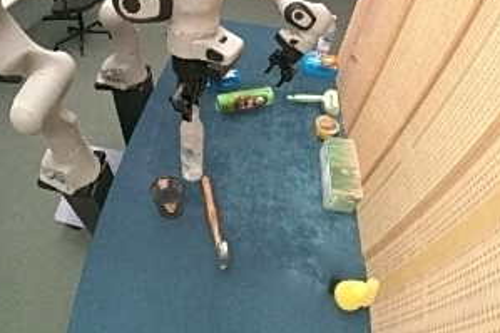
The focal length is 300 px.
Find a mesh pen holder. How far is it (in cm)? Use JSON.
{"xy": [166, 188], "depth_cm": 85.0}
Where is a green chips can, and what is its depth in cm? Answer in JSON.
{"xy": [253, 101], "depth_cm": 113.0}
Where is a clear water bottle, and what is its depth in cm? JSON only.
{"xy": [191, 164], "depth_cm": 72.8}
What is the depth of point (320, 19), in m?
0.935
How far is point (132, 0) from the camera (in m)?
0.376
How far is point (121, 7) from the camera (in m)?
0.385
